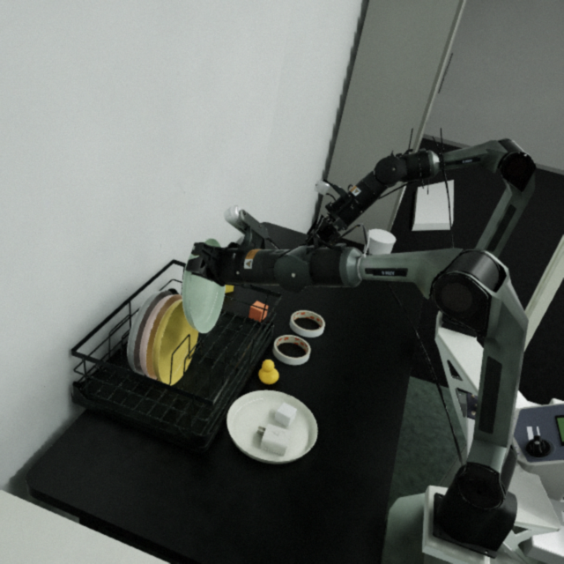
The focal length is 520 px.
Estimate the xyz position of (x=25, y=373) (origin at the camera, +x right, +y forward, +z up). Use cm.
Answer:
(-42.6, 87.0, -15.1)

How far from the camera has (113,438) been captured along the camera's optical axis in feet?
3.21

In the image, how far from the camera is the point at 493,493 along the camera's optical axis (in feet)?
2.28

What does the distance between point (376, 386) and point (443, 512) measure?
456mm

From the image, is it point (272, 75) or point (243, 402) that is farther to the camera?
point (272, 75)

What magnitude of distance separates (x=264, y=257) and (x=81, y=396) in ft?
1.62

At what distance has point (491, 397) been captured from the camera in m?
0.68

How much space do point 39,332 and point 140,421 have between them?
258mm

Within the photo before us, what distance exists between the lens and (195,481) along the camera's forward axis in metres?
0.93

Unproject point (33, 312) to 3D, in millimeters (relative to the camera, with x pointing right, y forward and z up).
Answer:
(-398, 841, -49)

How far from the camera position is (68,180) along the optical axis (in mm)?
821

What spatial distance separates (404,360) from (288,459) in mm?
466

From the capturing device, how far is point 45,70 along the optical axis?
27.58 inches

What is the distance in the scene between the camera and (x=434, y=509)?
0.82m

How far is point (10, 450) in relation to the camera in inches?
35.34

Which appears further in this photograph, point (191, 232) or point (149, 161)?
point (191, 232)

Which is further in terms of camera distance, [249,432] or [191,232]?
[191,232]
